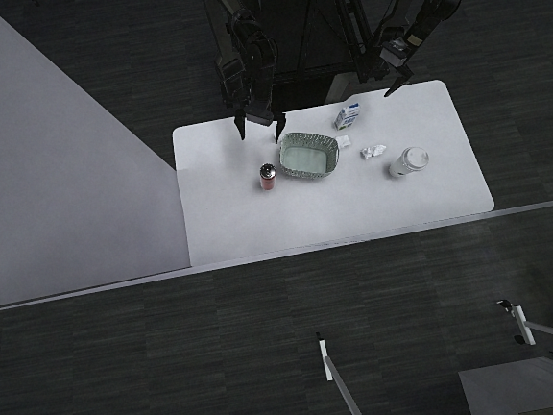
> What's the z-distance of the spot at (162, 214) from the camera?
65.4 centimeters.
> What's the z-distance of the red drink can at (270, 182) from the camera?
76.7 centimeters.
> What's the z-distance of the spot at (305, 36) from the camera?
79.2 centimeters.
